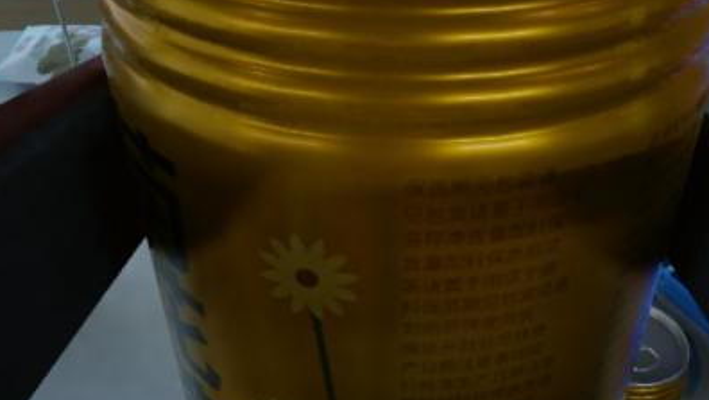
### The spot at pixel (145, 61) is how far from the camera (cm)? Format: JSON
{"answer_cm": 6.5}

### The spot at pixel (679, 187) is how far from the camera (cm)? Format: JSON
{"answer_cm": 7.5}

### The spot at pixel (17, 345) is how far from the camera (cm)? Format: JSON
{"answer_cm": 6.6}

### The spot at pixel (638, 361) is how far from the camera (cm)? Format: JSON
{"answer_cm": 36.7}

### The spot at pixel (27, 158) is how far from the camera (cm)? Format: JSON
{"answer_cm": 6.7}

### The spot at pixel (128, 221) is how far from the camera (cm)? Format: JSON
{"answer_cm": 9.1}

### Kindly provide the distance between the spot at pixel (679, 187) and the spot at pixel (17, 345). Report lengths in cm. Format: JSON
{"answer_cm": 6.2}

